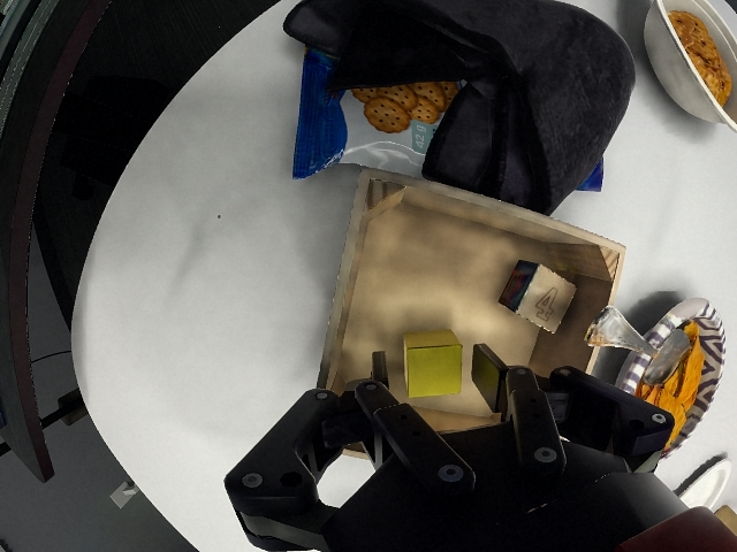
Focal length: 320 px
Depth of the wooden block at (x=544, y=297) minus depth of the surface at (x=318, y=503)?
Answer:
The wooden block at (x=544, y=297) is more remote from the camera than the surface at (x=318, y=503) by 0.084 m.
At what distance from the camera does the yellow block at (x=438, y=350) appear?
Answer:
Measured from the camera, the yellow block at (x=438, y=350) is 0.158 m away.
Which is farther away in this picture, the surface at (x=654, y=414) or the surface at (x=316, y=216)?
Answer:
Measured from the camera, the farther of the surface at (x=654, y=414) and the surface at (x=316, y=216) is the surface at (x=316, y=216).
Checking: how far is the corn chip at (x=690, y=367) from my camera right now?
Answer:
The distance between the lens and the corn chip at (x=690, y=367) is 0.151 m.
Compared with the surface at (x=640, y=426), is the surface at (x=460, y=137) closer to the camera? Return a boolean.
Answer:
false
What's the camera's distance to the surface at (x=639, y=182)?
Answer:
The camera sees the surface at (x=639, y=182) at a depth of 0.169 m.
